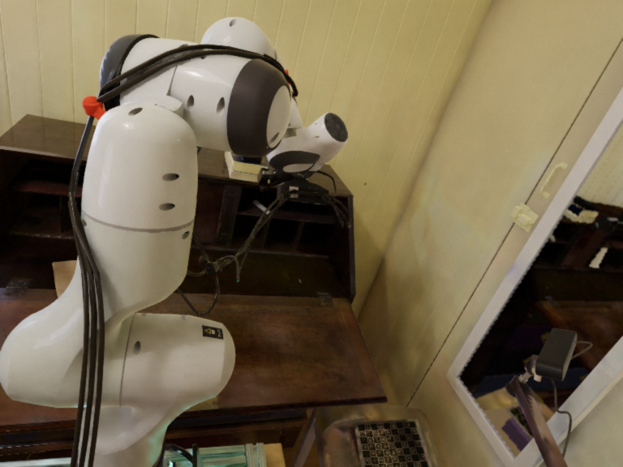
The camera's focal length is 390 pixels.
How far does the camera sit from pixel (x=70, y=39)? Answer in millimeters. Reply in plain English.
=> Looks like 1119 millimetres.
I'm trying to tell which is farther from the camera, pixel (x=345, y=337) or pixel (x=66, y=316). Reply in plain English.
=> Pixel (x=345, y=337).
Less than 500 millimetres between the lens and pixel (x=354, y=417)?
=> No.
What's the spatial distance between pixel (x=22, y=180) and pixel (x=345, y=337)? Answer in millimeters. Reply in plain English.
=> I get 1004 millimetres.
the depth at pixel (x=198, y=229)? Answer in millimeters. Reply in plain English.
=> It's about 1239 millimetres away.
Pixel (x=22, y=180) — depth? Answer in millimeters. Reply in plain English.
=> I'd estimate 1064 millimetres.
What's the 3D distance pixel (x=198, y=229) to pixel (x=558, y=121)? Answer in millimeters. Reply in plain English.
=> Roughly 1117 millimetres.
